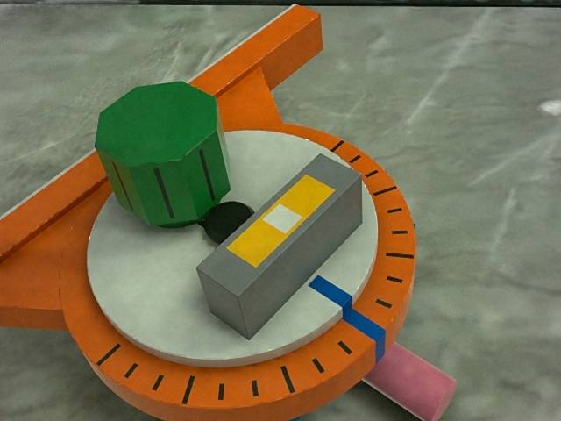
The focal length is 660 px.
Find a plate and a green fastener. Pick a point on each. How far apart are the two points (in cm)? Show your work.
Plate: pixel (213, 315), depth ≈ 15.8 cm
Green fastener: pixel (149, 159), depth ≈ 15.6 cm
Offset in the image plane ≈ 4.0 cm
Depth offset = 15.8 - 15.6 = 0.2 cm
Total distance = sqrt(offset in the image plane^2 + depth offset^2) = sqrt(4.0^2 + 0.2^2) = 4.0 cm
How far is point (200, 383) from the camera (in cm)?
15.2
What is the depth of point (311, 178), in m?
0.160
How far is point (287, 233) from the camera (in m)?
0.149
